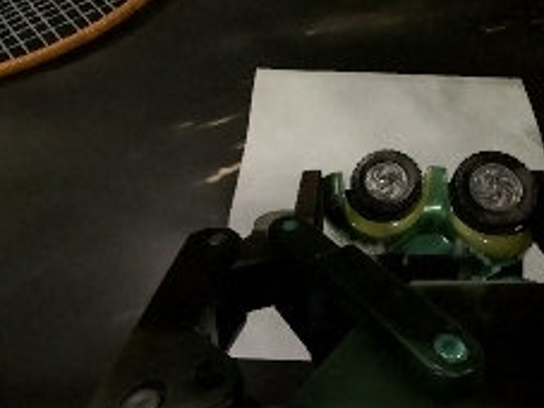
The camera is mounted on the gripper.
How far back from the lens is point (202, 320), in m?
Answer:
0.097 metres.
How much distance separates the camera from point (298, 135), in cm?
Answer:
24.2 centimetres.
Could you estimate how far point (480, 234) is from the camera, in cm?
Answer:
14.1 centimetres.
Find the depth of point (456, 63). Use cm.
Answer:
25.8 centimetres.
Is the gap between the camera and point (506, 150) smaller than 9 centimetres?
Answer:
No.
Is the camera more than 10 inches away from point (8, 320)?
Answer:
No.
